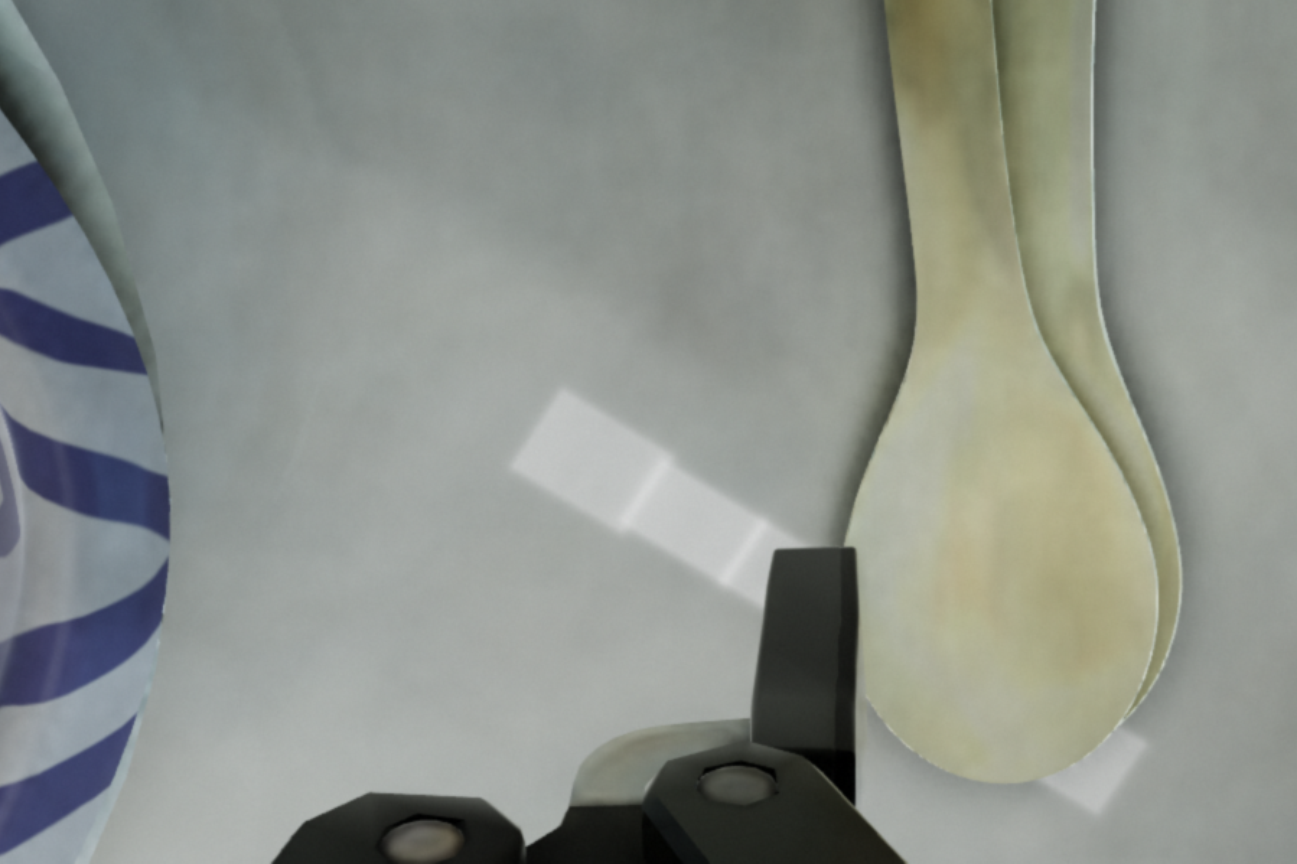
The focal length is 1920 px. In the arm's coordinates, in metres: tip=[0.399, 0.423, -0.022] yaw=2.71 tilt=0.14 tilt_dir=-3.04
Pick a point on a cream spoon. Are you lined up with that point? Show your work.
Cream spoon: at (1026, 496)
Going straight down, the gripper lands at: (1069, 476)
Error right in the image ≈ -0.005 m
Error up in the image ≈ -0.003 m
Image right, in the arm's axes = (cos(yaw), sin(yaw)) = (cos(2.71), sin(2.71)) = (-0.908, 0.418)
Image up, in the arm's axes = (-sin(yaw), cos(yaw)) = (-0.418, -0.908)
Move = error right × image right + error up × image up = -0.005 × (-0.908, 0.418) + (-0.003) × (-0.418, -0.908) = (0.006, 0.001) m
New position = tip + move = (0.399, 0.423) + (0.006, 0.001) = (0.405, 0.424) m
Distance to move = √(0.006² + 0.001²) = 0.006 m
Lined up (within 0.02 m)? 0.006 < 0.02, so yes
